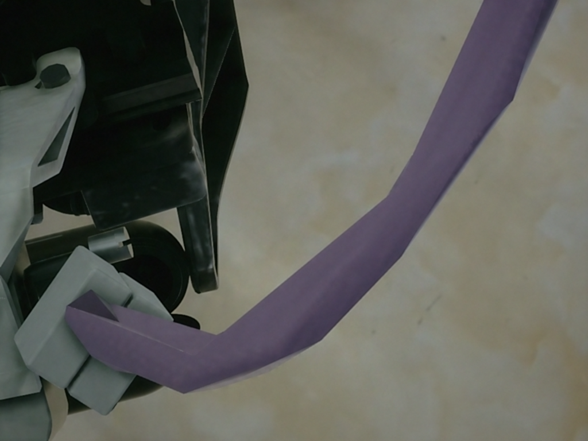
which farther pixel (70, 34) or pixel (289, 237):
pixel (289, 237)
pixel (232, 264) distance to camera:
73.9 cm
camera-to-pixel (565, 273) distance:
74.9 cm
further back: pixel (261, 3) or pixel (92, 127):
pixel (261, 3)
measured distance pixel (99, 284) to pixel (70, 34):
8.1 cm
